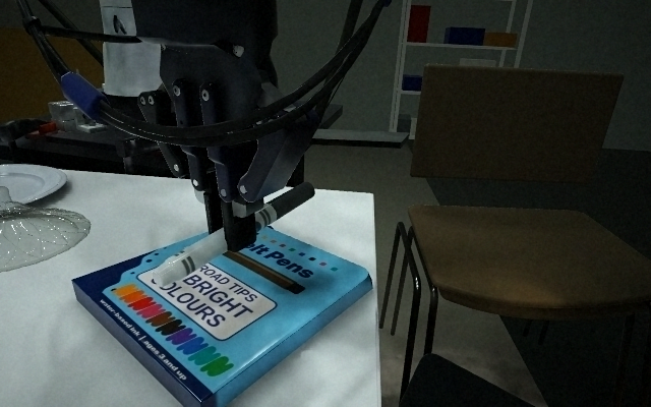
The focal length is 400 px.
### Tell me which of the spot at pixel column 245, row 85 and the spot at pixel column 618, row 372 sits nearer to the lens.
the spot at pixel column 245, row 85

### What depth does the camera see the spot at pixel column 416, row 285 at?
32 inches

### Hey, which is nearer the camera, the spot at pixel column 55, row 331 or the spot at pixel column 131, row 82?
the spot at pixel column 55, row 331

